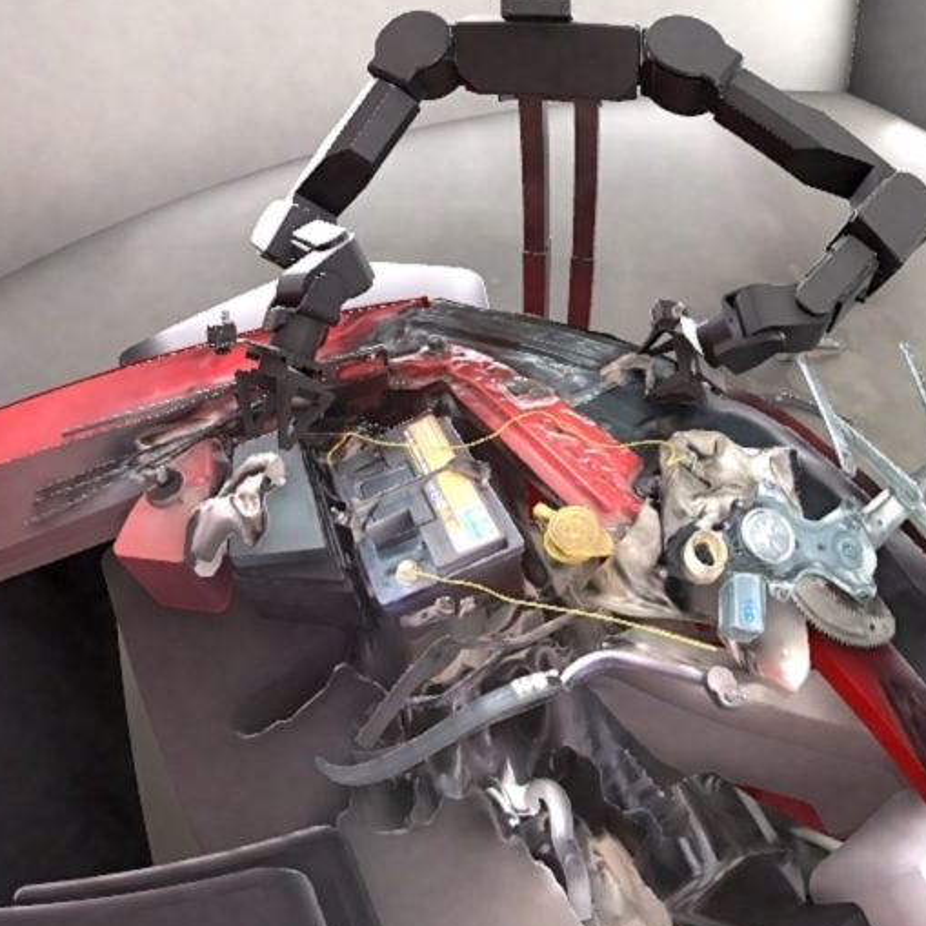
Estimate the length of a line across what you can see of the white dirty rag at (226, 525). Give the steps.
Physical span ≈ 16.0 cm
Endpoints: (187, 562), (287, 470)
Apparent span = √((287 − 187)² + (562 − 470)²) = 136 px
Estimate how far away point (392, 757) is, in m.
0.519
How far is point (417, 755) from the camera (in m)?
0.514
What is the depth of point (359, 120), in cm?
76.5
